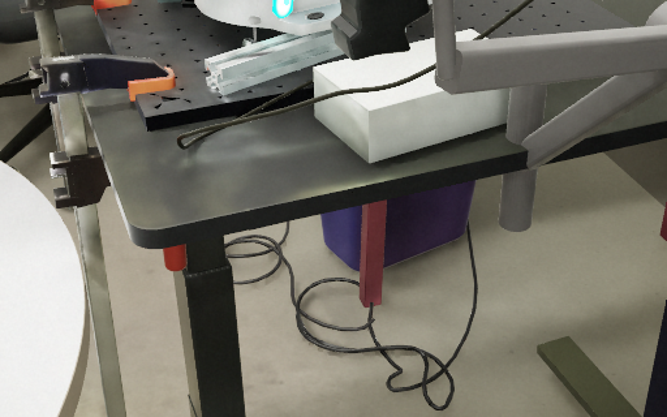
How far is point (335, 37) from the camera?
17.88 inches

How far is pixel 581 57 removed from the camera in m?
0.49

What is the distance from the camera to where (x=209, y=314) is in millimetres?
1012

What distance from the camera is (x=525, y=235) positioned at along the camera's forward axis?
85.44 inches

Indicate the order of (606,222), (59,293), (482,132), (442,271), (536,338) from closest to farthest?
(482,132)
(59,293)
(536,338)
(442,271)
(606,222)

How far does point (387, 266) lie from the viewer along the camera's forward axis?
206.4 centimetres

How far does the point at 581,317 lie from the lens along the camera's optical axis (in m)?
1.92

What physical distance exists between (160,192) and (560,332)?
1360 mm

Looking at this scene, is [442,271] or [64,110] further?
[442,271]

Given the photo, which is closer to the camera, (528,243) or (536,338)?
(536,338)

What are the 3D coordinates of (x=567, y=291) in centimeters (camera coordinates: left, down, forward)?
(-48.8, 17.3, 199.6)

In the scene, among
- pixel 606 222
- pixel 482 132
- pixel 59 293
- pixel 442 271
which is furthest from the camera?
pixel 606 222

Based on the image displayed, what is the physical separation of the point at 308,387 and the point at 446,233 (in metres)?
0.53

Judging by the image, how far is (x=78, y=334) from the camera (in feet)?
2.54

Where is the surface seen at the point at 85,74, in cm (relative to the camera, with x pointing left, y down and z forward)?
(19.8, -10.7, 76.5)

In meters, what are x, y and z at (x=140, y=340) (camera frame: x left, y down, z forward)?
(0.381, 0.261, 1.886)

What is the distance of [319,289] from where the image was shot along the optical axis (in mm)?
2013

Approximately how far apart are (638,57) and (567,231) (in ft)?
5.62

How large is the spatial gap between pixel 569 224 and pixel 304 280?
2.096 ft

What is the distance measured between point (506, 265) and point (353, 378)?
19.09 inches

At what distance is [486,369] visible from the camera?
1.80 meters

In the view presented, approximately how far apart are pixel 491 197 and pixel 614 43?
182.6 centimetres
